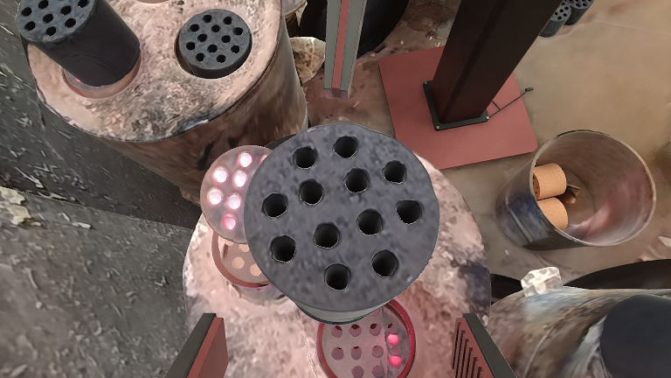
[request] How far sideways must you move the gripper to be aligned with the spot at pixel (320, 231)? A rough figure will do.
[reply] 0.01 m to the left
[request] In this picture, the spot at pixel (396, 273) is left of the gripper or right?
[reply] Right
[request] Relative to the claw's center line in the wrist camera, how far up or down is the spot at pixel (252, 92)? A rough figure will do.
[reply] 0.05 m up
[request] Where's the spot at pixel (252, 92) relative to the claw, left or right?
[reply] Left
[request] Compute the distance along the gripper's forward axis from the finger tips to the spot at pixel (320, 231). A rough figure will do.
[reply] 0.05 m
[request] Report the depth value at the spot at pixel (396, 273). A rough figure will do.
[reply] 0.18 m
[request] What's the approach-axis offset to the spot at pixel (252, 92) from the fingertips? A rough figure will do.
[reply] 0.41 m
